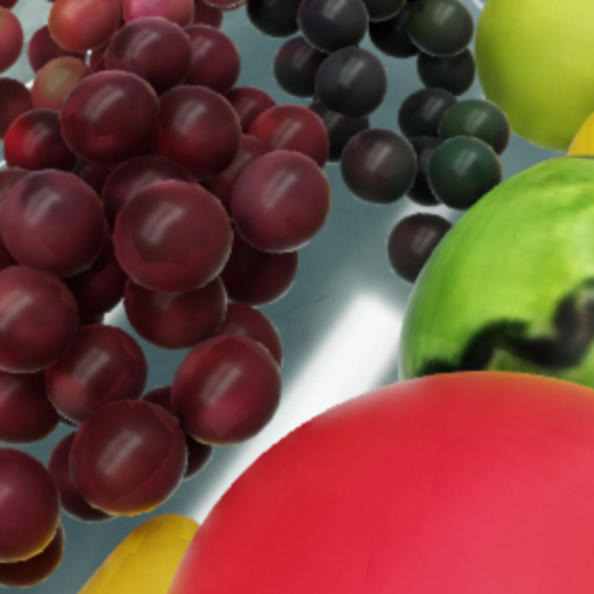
- Has the black grapes at (380,163) got more than 7 cm of space between it and the camera?
- yes
- What distance separates the black grapes at (380,163) from the dark red grapes at (84,228)?
- 6.5 cm
- Would you say the dark red grapes at (84,228) sits under 7 cm away from the camera?
- no
- Is the spot at pixel (553,330) nearer the camera than the spot at pixel (453,15) is?
- yes
- Depth reading at the spot at pixel (442,103)?
- 15.9 cm
- What's the range from the camera to the spot at pixel (484,344)?
- 9.7 cm
